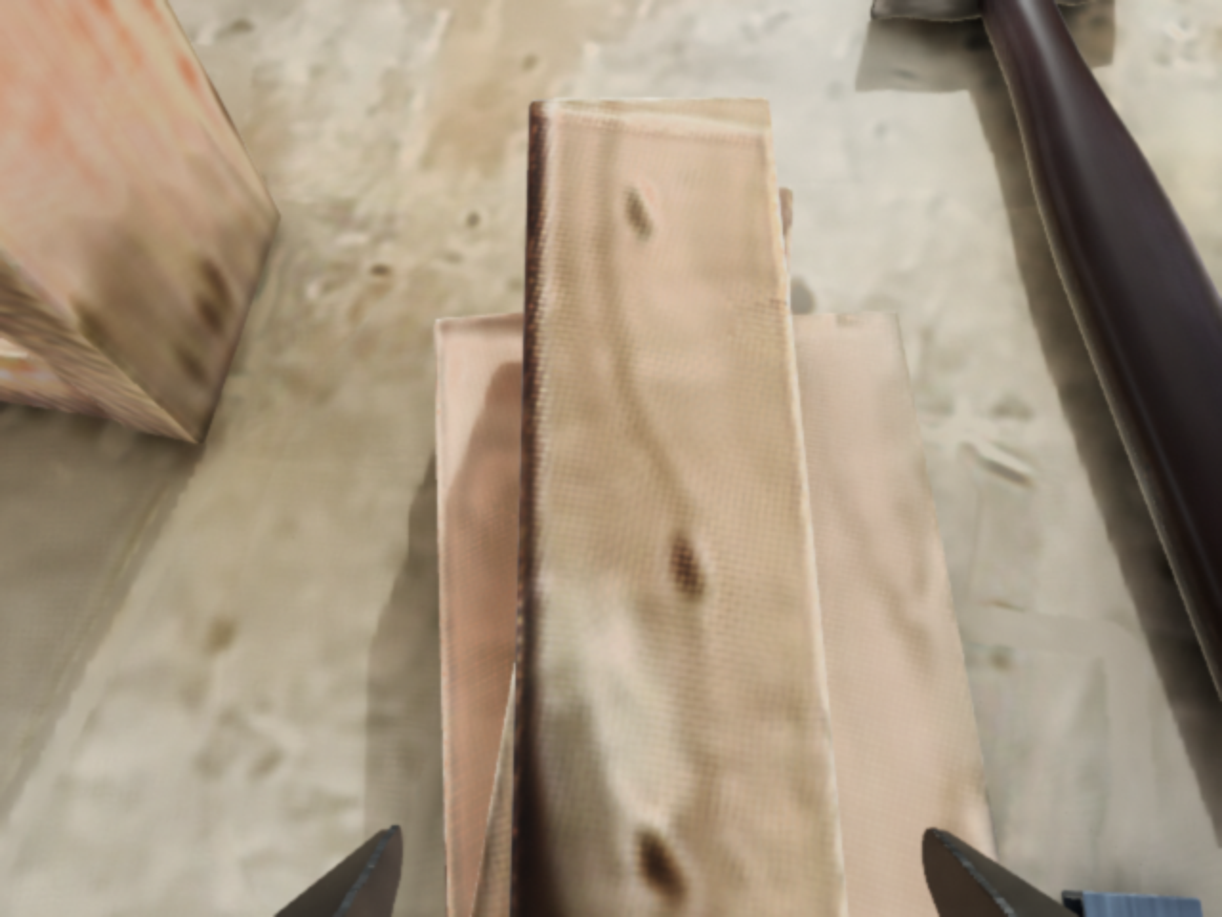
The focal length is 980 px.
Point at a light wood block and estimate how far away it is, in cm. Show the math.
Location: (619, 321)
Endpoints: (519, 507), (809, 507)
Size in pixels = 809 - 519 = 290 px
Actual size ≈ 4.6 cm
Distance from the camera = focal length * actual size / size in pixels = 980 * 4.6 / 290 = 15.5 cm
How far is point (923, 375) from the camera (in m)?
0.267
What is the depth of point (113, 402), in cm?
24.0
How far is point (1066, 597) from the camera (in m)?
0.243
